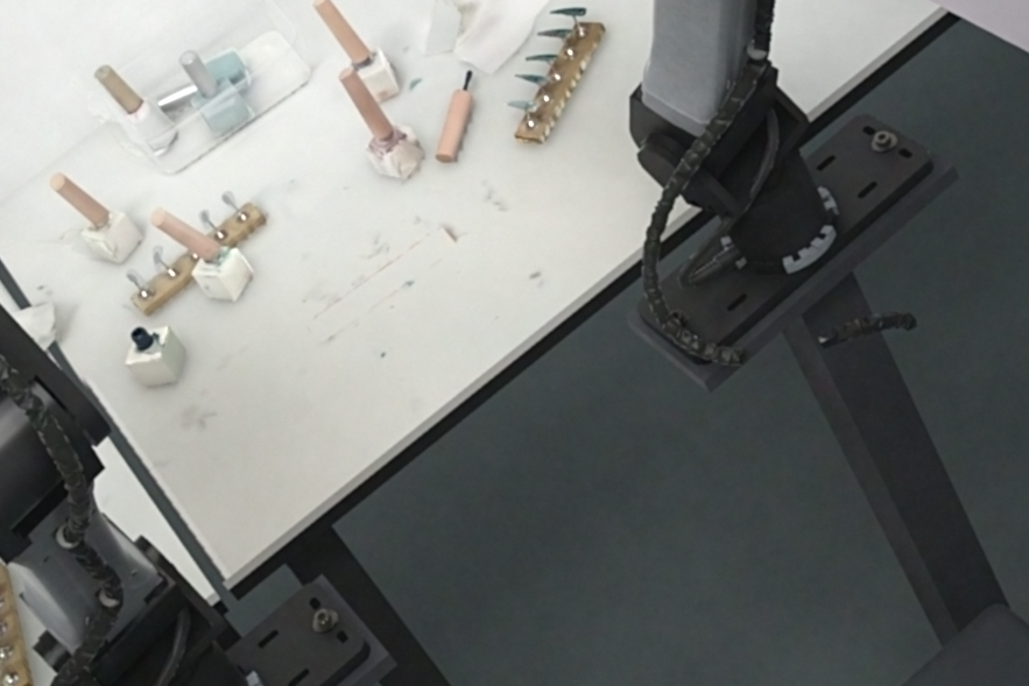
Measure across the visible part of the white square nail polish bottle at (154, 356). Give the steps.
Actual size ≈ 4.2 cm
Endpoints: (127, 356), (184, 356)
Apparent size = 184 - 127 = 57 px
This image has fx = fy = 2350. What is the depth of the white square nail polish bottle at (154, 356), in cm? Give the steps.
Distance = focal length × actual size / apparent size = 2350 × 4.2 / 57 = 173.2 cm
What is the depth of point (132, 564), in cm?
126.9
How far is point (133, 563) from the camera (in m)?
1.273
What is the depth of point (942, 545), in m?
1.643
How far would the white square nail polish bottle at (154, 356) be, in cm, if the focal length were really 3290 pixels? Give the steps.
Distance = focal length × actual size / apparent size = 3290 × 4.2 / 57 = 242.4 cm
